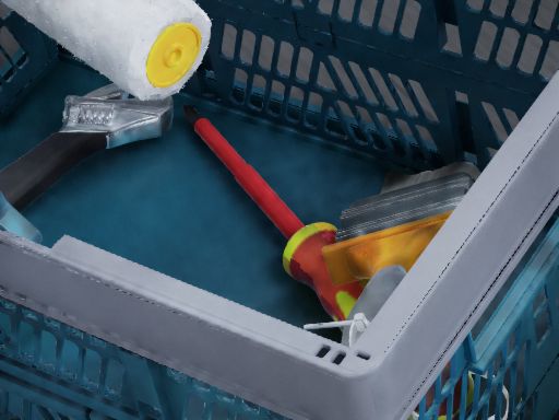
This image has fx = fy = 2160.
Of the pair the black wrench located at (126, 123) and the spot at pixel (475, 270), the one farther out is the black wrench located at (126, 123).
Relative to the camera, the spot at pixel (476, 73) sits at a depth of 76.1 cm.
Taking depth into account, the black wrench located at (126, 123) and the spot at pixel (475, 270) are 27.1 cm apart.
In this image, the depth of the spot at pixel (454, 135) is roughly 79.4 cm.
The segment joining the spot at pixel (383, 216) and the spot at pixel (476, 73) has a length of 6.0 cm.
